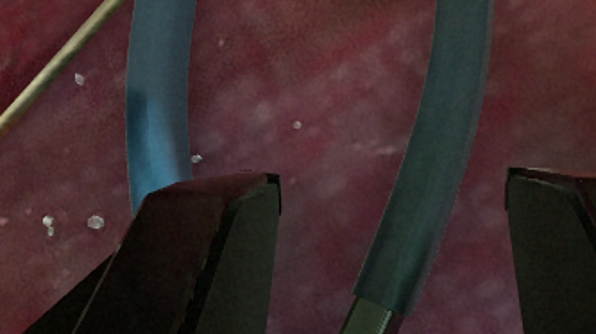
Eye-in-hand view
**Give me the depth of point [446, 79].**
0.172 metres.

**Give me the direct distance from the pliers at [423, 167] to point [434, 43].**
Somewhere around 0.028 metres.

**Find the distance between point [156, 250] and the camera.**
Roughly 0.067 metres from the viewpoint.

**Which has the larger depth value, point [160, 293] or point [412, 183]?**
Point [412, 183], I'd say.

**How much distance separates the camera from the pliers at [423, 167]?**
0.170 metres from the camera.

**What depth would a depth sensor at the camera report for point [158, 163]?**
I'd estimate 0.194 metres.

**How much is the distance from point [158, 163] to point [160, 293]?**
My estimate is 0.134 metres.

**Depth to point [434, 43], please.**
It's 0.176 metres away.

